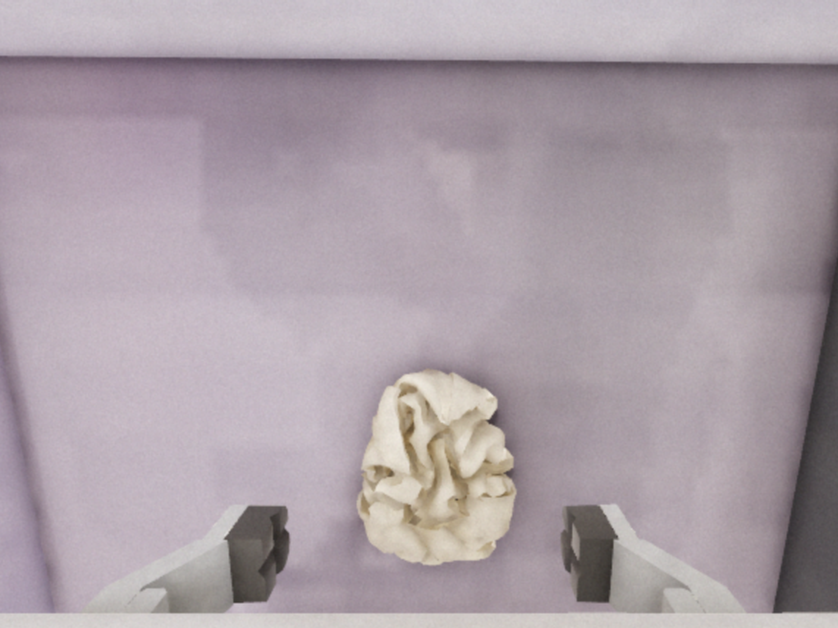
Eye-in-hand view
Left or right: where is the beige cloth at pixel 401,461 relative to the jaws? Left, judging by the image.
How much farther forward along the approach axis is the beige cloth than the fingertips in centimeters? Around 4.8 centimeters to go.
fingers to the spot at pixel 38,586 how far
[centimeters] 22.3 centimeters in a straight line.
How far are the pincers' tips from the spot at pixel 60,319 in centimeters? Estimated at 18.5 centimeters.
